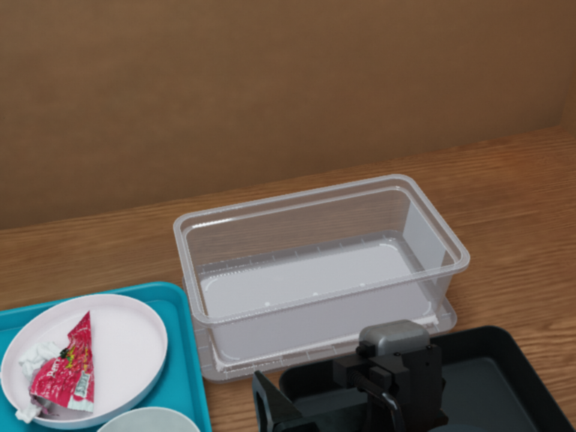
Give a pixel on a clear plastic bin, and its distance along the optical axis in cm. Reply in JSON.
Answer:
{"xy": [298, 265], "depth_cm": 86.5}

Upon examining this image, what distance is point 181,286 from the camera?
2.822 feet

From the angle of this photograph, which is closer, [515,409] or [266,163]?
[515,409]

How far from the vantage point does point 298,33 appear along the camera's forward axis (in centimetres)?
90.5

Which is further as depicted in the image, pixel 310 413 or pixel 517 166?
pixel 517 166

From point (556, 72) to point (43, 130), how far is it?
31.83 inches

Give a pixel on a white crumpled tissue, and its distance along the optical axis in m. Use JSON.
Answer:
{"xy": [37, 354], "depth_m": 0.722}

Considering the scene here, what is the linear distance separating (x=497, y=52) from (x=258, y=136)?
1.302 feet

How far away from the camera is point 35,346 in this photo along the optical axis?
727 mm

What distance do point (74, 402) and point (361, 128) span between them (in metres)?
0.59

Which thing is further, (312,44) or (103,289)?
(312,44)

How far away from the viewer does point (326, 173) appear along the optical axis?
1054 mm

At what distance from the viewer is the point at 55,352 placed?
0.72 m

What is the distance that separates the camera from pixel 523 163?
3.481ft

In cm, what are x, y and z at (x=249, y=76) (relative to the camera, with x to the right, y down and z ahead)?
(-5.4, -19.7, 92.2)

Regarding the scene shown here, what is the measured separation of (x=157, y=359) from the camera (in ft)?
2.48

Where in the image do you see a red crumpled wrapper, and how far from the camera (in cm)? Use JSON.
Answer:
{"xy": [61, 385], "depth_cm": 68.5}

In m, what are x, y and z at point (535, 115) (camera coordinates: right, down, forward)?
(0.425, -0.172, 1.120)

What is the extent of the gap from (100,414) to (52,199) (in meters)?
0.39

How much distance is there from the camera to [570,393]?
71.1 centimetres
